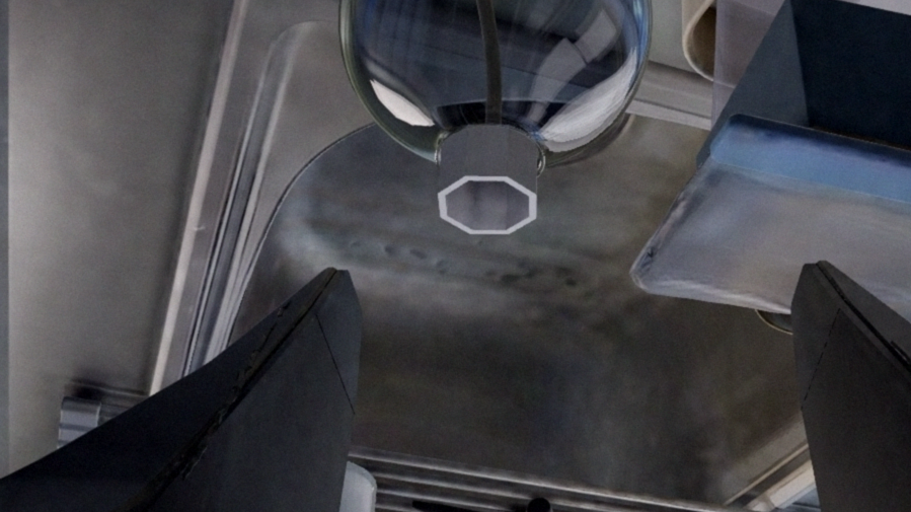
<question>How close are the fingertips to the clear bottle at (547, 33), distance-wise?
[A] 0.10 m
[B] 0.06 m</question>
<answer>[A] 0.10 m</answer>
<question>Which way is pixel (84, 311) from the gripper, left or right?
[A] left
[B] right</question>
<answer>[A] left</answer>
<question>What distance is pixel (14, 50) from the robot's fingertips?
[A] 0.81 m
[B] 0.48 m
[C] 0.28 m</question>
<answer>[C] 0.28 m</answer>
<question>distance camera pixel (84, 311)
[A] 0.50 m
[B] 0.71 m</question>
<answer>[A] 0.50 m</answer>
